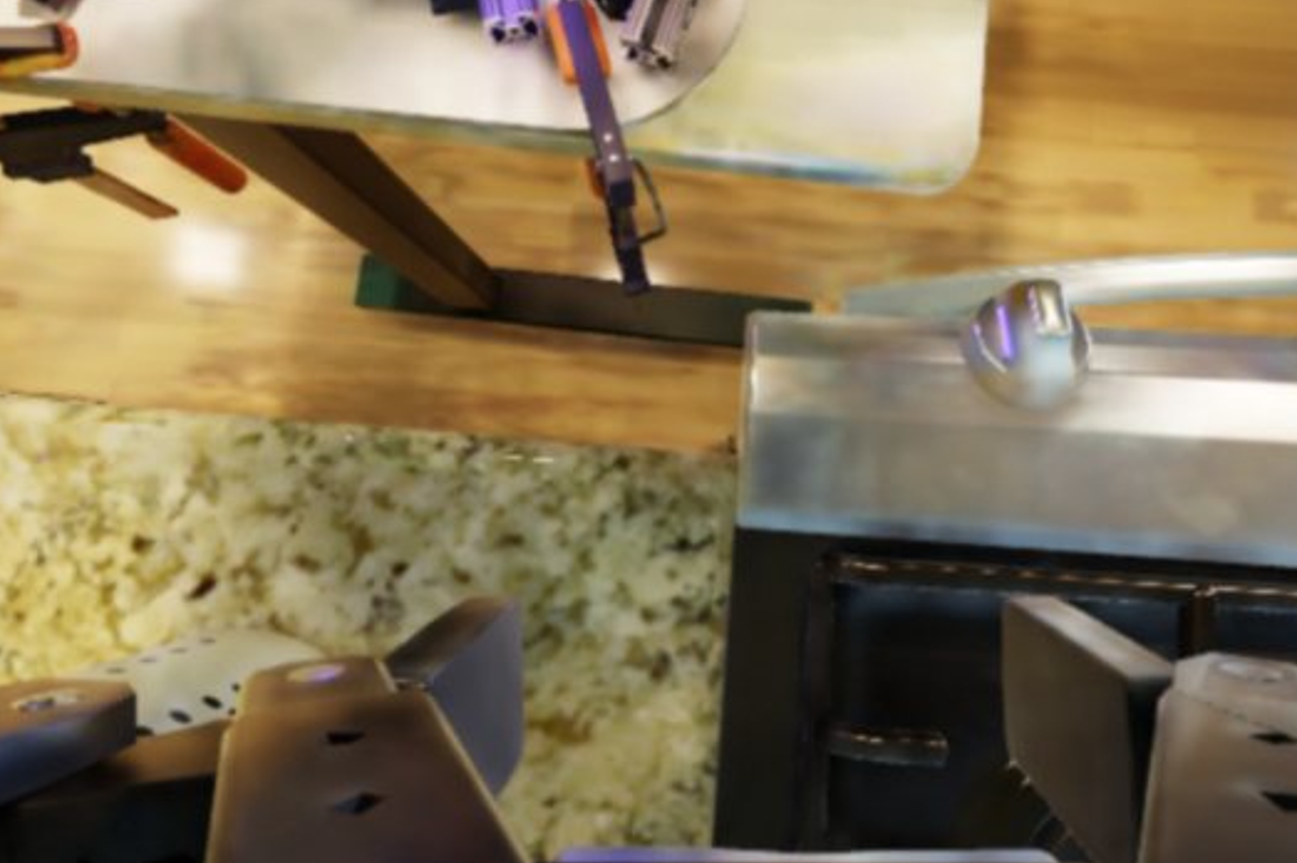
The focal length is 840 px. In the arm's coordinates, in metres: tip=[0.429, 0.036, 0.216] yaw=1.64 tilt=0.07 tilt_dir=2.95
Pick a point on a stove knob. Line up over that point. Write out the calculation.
Stove knob: pixel (1018, 338)
Spot straight below the gripper: (732, 546)
Gap right in the picture ≈ 0.107 m
Gap up in the picture ≈ 0.078 m
Picture right, in the arm's axes = (cos(yaw), sin(yaw)) = (cos(1.64), sin(1.64)) = (-0.069, 0.998)
Picture up, in the arm's axes = (-sin(yaw), cos(yaw)) = (-0.998, -0.069)
Move = gap right × picture right + gap up × picture up = 0.107 × (-0.069, 0.998) + 0.078 × (-0.998, -0.069) = (-0.085, 0.101) m
New position = tip + move = (0.429, 0.036) + (-0.085, 0.101) = (0.344, 0.137) m
Distance to move = √((-0.085)² + 0.101²) = 0.132 m
Lined up to begin with (within 0.02 m)? 0.132 ≥ 0.02, so no
